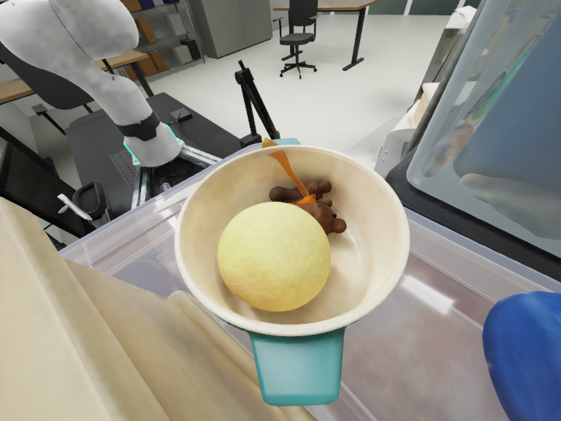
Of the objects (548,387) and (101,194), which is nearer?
(548,387)

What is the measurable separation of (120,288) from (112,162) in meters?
1.012

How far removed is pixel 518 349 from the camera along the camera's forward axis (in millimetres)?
86

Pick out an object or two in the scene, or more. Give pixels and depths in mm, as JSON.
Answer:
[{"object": "small brown bear", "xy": [296, 197], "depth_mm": 153}, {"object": "yellow ball", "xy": [259, 269], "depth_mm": 85}]

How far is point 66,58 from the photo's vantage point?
41.5 cm

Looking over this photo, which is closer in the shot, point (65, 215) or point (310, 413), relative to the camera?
point (310, 413)

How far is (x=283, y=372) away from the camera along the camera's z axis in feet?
0.213

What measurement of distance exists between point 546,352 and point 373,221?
0.276 ft

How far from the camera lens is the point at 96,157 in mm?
847

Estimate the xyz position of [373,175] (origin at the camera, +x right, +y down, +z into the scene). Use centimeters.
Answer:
(5.8, -2.2, 11.7)

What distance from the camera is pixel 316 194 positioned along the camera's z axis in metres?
0.151

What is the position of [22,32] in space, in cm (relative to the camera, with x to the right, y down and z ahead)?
(-51.0, -35.1, 37.1)

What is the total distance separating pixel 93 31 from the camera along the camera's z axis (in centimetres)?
40.5

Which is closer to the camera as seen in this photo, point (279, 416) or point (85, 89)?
point (279, 416)

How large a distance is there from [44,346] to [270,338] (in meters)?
0.061

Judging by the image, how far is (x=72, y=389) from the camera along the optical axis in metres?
0.024

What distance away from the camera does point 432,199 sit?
231 mm
